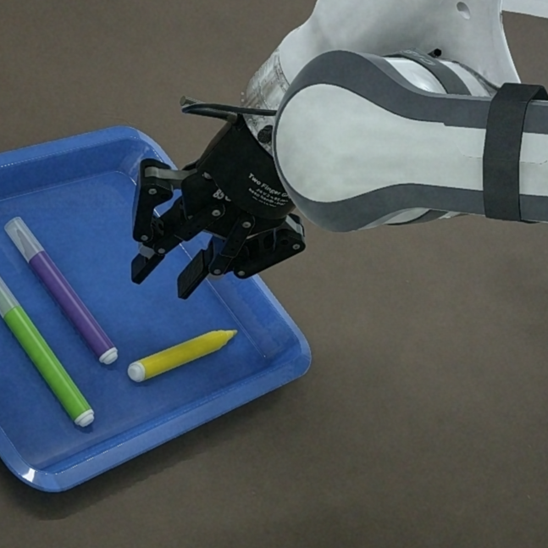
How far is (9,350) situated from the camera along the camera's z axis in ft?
3.535

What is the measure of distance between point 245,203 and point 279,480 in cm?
25.4

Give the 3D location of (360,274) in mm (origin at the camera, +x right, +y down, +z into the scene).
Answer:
(80, 1, 1386)

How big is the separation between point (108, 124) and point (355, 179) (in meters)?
0.536

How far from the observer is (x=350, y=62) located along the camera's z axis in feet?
2.709

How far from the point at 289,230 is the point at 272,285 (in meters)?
0.227

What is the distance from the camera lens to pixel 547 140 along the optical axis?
0.753m

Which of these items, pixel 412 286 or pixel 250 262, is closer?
pixel 250 262

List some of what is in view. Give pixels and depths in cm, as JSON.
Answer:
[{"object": "yellow pen", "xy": [163, 363], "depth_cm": 114.0}, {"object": "green pen", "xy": [32, 339], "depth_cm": 107.7}, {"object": "purple pen", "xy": [46, 274], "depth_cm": 113.1}]

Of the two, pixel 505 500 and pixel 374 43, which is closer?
pixel 374 43

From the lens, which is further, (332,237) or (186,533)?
(332,237)

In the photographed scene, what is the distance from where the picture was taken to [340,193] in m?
0.823

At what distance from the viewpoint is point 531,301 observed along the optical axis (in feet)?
5.014

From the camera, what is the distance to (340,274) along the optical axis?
1369 mm

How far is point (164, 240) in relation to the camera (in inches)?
41.93

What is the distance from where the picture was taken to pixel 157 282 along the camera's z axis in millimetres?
1215

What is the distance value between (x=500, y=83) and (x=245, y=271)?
284 mm

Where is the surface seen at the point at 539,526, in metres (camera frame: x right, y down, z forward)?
(0.230, 0.219, 1.306)
